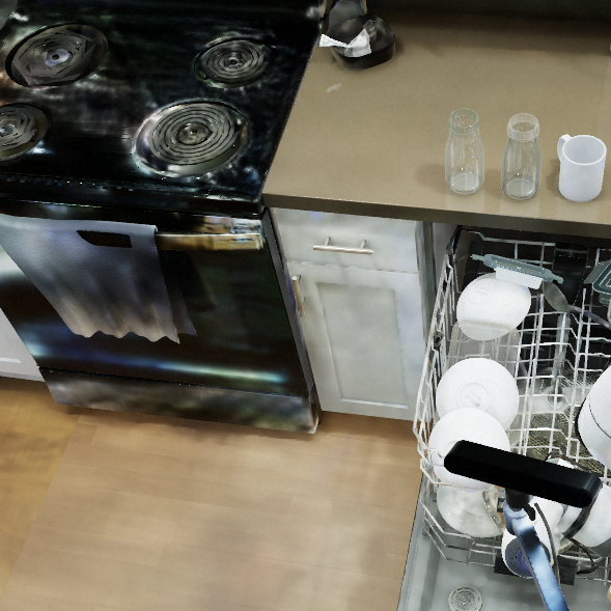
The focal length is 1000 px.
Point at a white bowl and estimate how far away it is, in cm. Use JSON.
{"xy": [468, 386], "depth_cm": 195.8}
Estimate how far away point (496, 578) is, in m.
2.272
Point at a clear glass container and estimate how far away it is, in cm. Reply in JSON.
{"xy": [462, 122], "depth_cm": 187.7}
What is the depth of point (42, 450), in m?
2.786
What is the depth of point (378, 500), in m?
2.626
